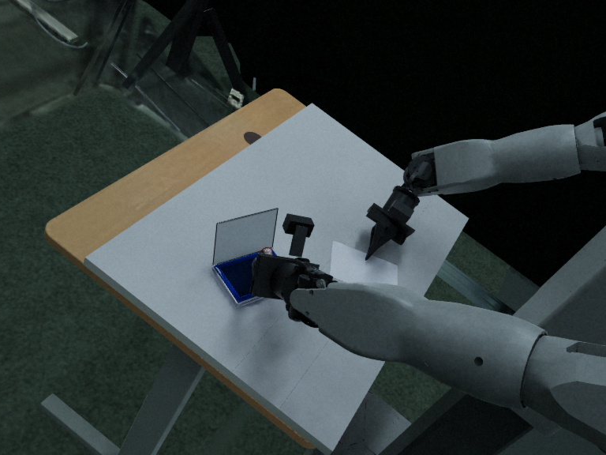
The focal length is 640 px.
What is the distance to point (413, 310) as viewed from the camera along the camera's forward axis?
789 millimetres

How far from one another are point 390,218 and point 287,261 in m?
0.36

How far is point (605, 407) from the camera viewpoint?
0.63m

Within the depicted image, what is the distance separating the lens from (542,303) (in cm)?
104.6

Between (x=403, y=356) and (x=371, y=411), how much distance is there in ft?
3.07

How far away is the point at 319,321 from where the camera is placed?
0.86 m

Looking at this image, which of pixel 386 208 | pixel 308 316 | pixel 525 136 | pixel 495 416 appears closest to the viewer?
pixel 308 316

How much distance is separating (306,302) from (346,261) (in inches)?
17.21

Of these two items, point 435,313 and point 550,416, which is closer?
point 550,416

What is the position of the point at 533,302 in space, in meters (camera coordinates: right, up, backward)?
(0.404, -0.131, -1.107)

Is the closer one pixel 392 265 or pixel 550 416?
pixel 550 416

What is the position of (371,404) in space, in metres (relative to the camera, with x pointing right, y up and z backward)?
(0.180, -0.464, -1.684)

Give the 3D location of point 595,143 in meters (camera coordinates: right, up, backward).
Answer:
(0.545, 0.157, -1.174)

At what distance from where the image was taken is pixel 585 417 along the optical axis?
642 millimetres

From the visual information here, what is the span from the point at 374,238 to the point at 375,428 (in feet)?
1.95

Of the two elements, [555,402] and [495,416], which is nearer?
[555,402]

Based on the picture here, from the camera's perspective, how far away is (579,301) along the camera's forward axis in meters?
0.92

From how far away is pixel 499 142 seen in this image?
1.26 meters

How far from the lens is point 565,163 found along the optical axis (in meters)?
1.20

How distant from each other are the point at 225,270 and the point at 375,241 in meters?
0.34

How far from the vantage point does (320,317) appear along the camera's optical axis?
33.66 inches

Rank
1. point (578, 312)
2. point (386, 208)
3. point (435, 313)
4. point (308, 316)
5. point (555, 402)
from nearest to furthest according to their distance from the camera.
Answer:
point (555, 402) < point (435, 313) < point (308, 316) < point (578, 312) < point (386, 208)

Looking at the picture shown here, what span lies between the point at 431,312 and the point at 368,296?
8.4cm
